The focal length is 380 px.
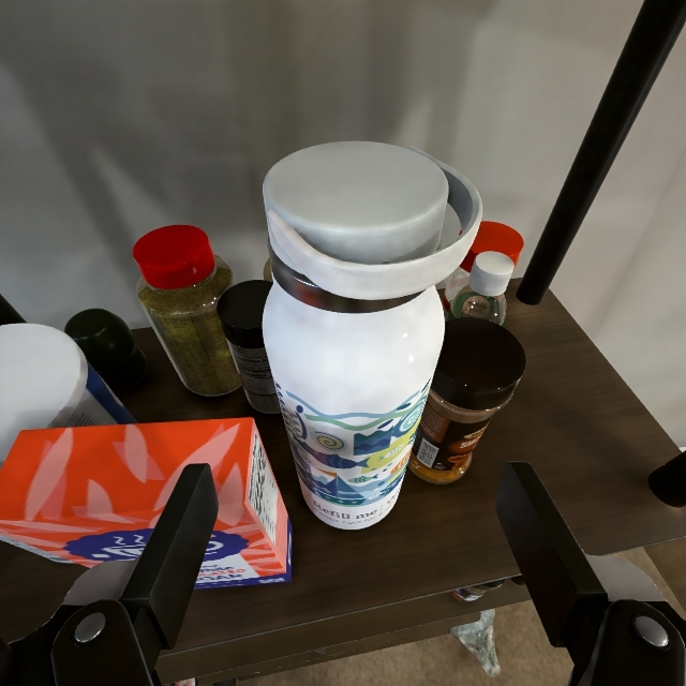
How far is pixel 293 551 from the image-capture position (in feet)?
0.905

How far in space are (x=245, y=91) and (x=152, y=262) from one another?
22.6 cm

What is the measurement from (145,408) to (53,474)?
22.2 centimetres

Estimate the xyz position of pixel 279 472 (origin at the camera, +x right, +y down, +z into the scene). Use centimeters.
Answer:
(-5.3, 10.7, 31.4)

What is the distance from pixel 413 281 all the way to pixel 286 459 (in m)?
0.259

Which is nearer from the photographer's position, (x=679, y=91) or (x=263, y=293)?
(x=263, y=293)

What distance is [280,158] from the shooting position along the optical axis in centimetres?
42.5

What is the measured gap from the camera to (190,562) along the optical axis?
95 millimetres

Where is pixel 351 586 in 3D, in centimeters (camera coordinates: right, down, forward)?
(0.6, 16.8, 26.1)

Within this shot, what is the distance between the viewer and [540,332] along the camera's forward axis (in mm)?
411

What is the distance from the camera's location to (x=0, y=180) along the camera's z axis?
0.395 meters

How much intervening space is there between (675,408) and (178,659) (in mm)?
1395

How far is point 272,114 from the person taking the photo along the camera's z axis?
0.392 meters

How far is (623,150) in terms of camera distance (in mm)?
489

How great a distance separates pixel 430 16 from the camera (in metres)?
0.355

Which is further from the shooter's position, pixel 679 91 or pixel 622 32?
pixel 679 91

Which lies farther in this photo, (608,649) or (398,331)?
(398,331)

